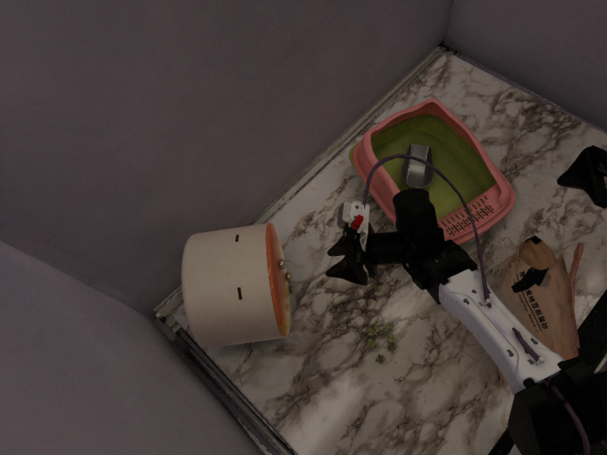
In camera coordinates, point (x=290, y=443) has a depth of 91.2cm.
Between point (x=156, y=392) and point (x=290, y=164), the one more in the foreground is point (x=156, y=392).
When point (x=108, y=367) and point (x=303, y=232) are compared by camera distance, the farther is point (x=303, y=232).
The segment joining point (x=156, y=392) and point (x=290, y=164) has a length of 66.0cm.
In camera coordinates, point (x=196, y=372) has a depth of 100.9cm.
From the viewpoint of this photo, point (x=411, y=41) is 122.9cm away.
The distance from point (x=290, y=443) to point (x=196, y=372) is 26.5cm.
